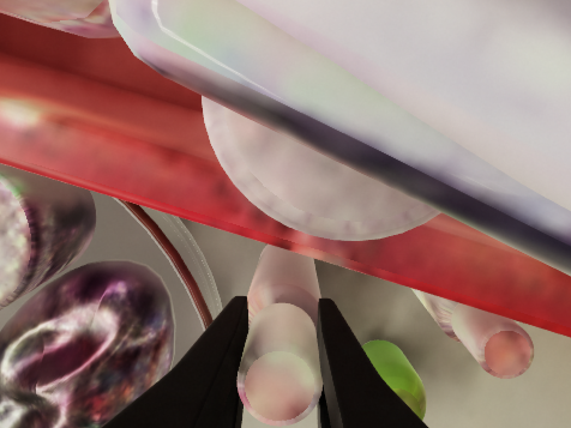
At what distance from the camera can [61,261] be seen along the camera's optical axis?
0.578 ft

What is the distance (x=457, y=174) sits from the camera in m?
0.038

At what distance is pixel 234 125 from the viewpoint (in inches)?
3.36

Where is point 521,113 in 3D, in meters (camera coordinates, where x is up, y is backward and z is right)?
(0.007, -0.032, 0.016)

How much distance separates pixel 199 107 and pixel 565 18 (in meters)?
0.173

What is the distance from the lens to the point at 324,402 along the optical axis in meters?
0.100

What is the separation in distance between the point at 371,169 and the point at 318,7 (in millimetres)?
15

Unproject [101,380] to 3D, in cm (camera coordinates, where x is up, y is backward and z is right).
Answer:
(-5.8, -17.8, -6.6)

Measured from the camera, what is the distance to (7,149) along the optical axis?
11.6 centimetres

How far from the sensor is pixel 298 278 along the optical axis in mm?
133

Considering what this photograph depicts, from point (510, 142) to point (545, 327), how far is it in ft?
0.344

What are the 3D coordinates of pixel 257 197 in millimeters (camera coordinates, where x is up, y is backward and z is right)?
(4, -89, -5)

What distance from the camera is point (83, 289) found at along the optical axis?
17.9 centimetres

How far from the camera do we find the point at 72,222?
0.176 m

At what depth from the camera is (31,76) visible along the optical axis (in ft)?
0.517
